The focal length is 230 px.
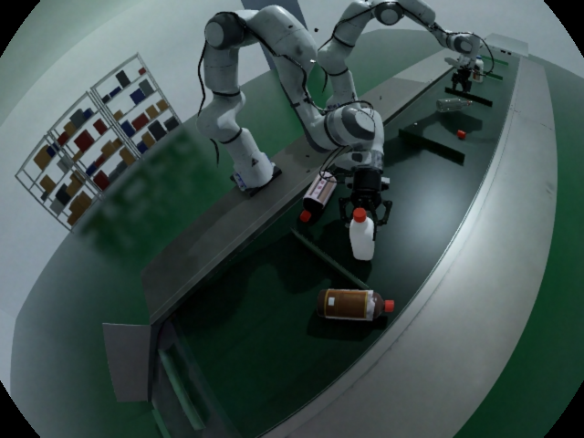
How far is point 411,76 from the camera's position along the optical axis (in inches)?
50.29

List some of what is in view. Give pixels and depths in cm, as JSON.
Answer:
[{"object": "clear bottle", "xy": [440, 105], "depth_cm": 90.3}, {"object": "green belt cleat", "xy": [299, 236], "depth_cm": 71.9}, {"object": "white bottle", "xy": [360, 246], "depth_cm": 54.5}, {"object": "black bottle", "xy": [318, 188], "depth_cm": 74.6}, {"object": "brown bottle", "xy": [351, 302], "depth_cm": 48.7}]

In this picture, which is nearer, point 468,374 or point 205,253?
point 468,374

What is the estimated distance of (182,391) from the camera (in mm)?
513

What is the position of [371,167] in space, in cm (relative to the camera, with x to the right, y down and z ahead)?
(19.7, -12.7, 53.4)

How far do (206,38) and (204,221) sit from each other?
71.3 cm

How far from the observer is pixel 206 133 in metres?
0.670

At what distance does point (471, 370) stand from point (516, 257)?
343 mm

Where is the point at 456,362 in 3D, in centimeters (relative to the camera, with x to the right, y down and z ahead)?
(37.5, 32.7, 35.4)

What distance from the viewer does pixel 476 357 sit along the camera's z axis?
0.339 metres

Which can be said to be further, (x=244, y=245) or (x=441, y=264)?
(x=244, y=245)

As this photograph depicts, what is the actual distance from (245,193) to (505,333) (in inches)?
40.46

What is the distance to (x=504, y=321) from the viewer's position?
35.3 cm

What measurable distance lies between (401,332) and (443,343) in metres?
0.112

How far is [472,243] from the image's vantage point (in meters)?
0.509

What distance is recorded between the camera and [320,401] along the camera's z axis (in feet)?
1.317

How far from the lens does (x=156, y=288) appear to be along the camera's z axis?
0.786 m

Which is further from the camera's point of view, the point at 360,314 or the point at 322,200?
the point at 322,200
